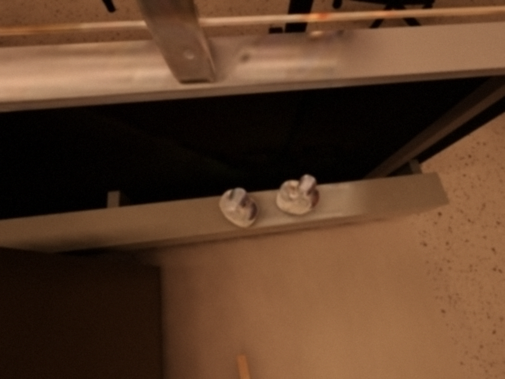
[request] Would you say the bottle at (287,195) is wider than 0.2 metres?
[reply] no
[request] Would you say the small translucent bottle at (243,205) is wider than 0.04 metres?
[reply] yes
